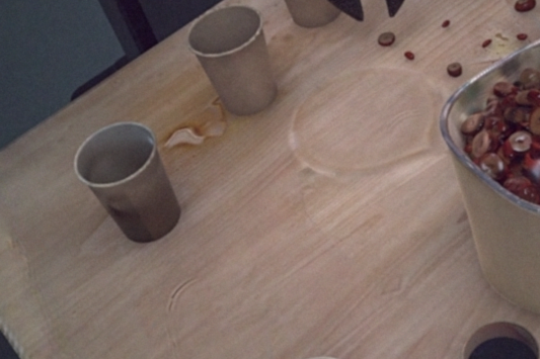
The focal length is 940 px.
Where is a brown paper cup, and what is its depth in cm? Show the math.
Position in the image: (231, 64)
Opposite edges: (212, 10), (270, 105)
Size in the image = sqrt((270 - 212)**2 + (105 - 10)**2) = 111 px
Actual size ~ 10.2 cm
Depth = focal length * actual size / size in the image = 940 * 10.2 / 111 = 86.4 cm
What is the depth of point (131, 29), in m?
1.178
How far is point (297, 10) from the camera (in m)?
0.930
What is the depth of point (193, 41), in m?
0.848
